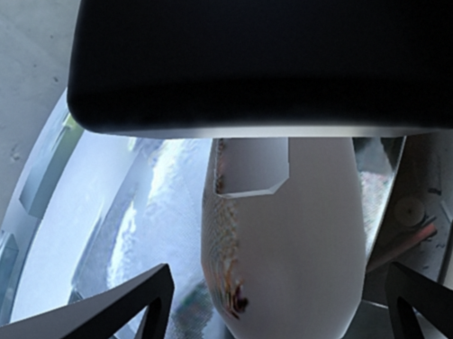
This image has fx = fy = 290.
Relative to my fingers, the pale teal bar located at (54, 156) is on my left.
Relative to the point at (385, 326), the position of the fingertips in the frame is higher.
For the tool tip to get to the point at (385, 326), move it 58 mm right, 47 mm down and 7 mm forward.
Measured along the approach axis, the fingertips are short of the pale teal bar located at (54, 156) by 151 mm.
